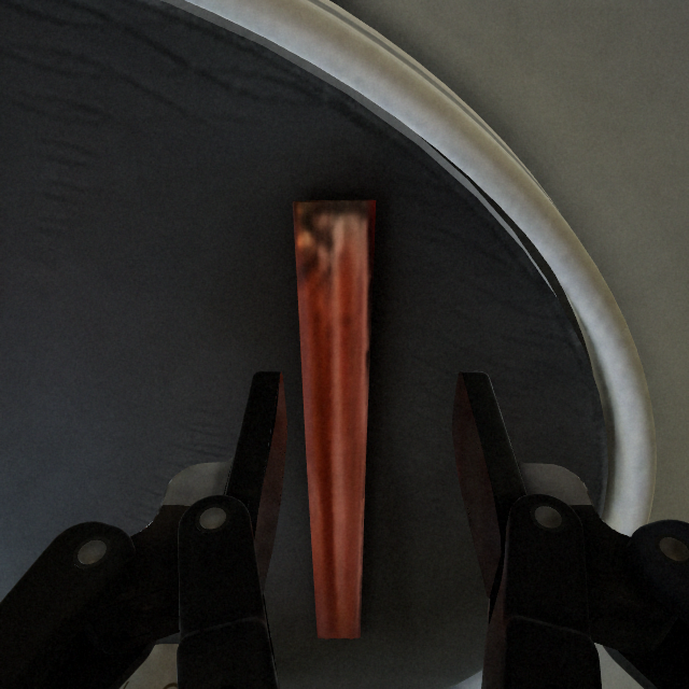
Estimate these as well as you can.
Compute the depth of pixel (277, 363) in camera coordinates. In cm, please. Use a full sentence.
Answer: Along the camera's viewing axis, pixel (277, 363) is 17.5 cm out.
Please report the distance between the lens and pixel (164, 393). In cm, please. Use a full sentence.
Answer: Pixel (164, 393) appears at a camera distance of 18.2 cm.
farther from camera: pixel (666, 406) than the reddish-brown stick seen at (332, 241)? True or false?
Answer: true
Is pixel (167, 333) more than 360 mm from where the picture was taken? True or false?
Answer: false
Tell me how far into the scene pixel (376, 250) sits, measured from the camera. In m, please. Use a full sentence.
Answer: In camera coordinates, pixel (376, 250) has a depth of 0.151 m.
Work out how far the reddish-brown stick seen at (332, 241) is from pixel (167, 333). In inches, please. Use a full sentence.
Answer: As the crow flies, the reddish-brown stick seen at (332, 241) to pixel (167, 333) is 2.3 in.
